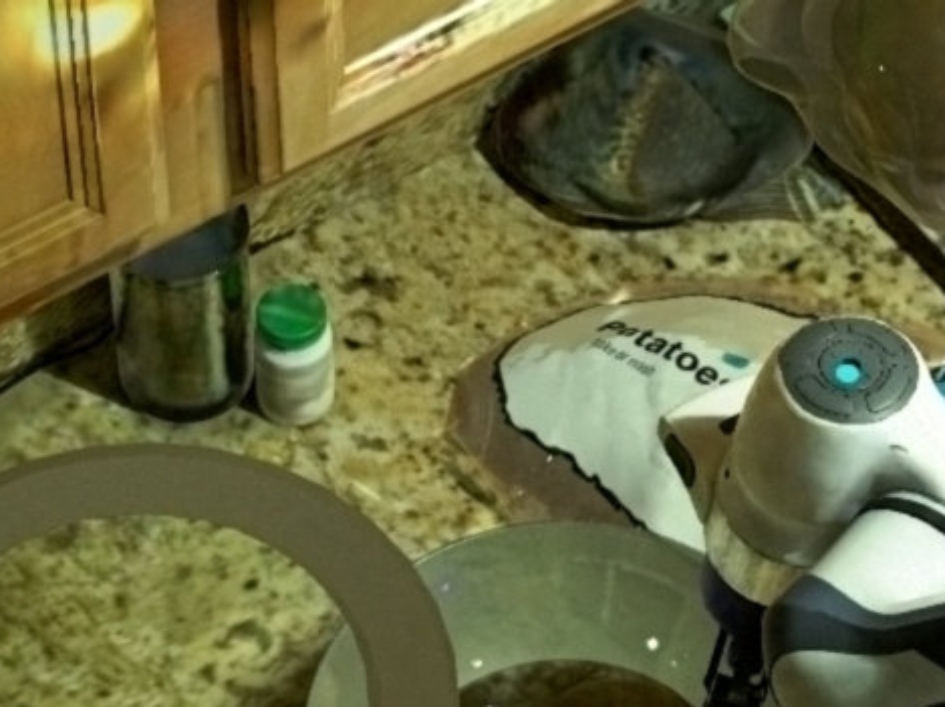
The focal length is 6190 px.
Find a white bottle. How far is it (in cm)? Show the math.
Pixel: (311, 379)
Edge pixels: (256, 375), (334, 371)
Span in pixels = √((334 − 256)² + (375 − 371)²) = 78 px
Real span ≈ 4.6 cm
Depth = focal length × real span / span in pixels = 6190 × 4.6 / 78 = 365.1 cm
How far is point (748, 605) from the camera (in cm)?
324.8
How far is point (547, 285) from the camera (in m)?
3.753
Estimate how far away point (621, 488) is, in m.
3.599
